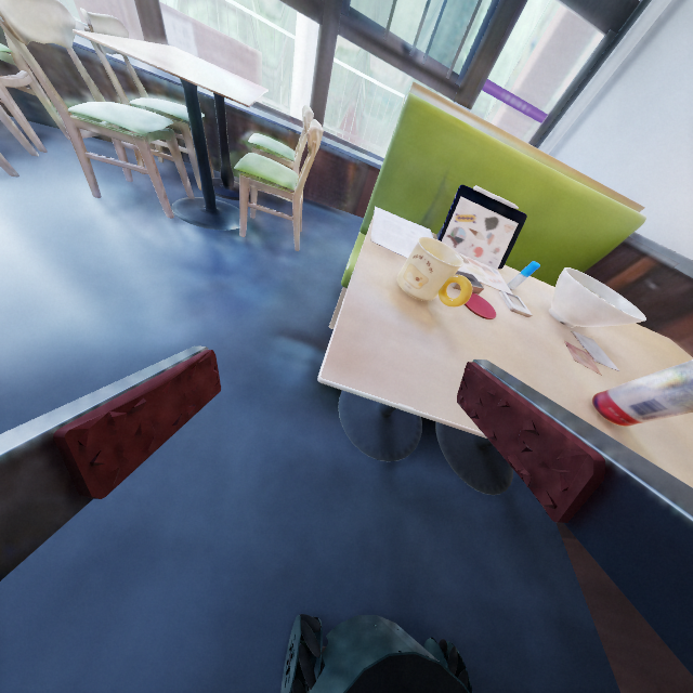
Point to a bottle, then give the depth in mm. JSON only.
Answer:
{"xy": [676, 388], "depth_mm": 297}

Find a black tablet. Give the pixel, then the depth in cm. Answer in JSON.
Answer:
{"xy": [496, 208], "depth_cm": 65.5}

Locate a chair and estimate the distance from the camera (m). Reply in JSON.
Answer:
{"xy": [279, 174], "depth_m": 1.431}

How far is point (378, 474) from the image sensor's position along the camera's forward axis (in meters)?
0.893

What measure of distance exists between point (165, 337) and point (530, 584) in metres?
1.892

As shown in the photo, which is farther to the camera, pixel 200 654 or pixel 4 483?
pixel 200 654

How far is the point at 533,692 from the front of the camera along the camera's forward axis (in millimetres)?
648

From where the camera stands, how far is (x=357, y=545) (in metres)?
0.732

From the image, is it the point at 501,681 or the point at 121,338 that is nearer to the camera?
the point at 501,681

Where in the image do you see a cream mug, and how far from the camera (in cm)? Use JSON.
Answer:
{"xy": [431, 282], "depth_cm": 38.3}

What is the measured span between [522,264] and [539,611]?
1612 millimetres

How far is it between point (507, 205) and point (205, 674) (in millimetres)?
1534

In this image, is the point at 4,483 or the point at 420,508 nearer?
the point at 4,483

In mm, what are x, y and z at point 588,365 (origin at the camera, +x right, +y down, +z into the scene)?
(564, 44, 475)

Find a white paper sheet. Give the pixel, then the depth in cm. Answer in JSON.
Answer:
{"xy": [390, 236], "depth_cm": 58.4}

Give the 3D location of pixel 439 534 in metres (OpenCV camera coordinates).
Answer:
(0.376, 0.762, 0.828)

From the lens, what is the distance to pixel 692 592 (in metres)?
0.025

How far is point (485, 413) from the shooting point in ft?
0.193

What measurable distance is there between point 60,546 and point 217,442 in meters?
0.397

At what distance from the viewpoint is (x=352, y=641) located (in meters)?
0.501

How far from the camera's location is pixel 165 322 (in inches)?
39.96

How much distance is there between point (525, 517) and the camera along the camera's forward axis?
978 millimetres

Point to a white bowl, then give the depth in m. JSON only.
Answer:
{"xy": [612, 310], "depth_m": 0.475}
